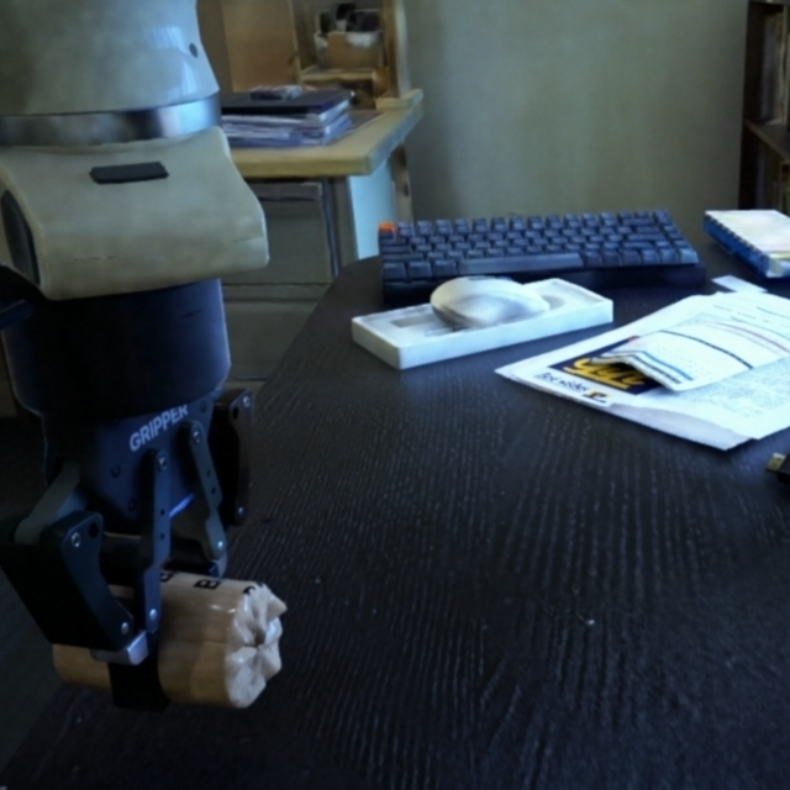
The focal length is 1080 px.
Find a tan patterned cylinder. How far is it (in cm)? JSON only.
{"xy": [230, 659], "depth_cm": 40.7}
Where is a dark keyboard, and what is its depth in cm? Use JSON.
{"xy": [602, 247], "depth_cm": 105.5}
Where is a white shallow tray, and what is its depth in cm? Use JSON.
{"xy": [563, 310], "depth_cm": 91.5}
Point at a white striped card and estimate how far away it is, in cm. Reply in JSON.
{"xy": [677, 357], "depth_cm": 81.9}
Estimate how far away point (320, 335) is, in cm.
93.3
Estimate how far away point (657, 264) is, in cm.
103.8
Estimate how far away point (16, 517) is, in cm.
35.4
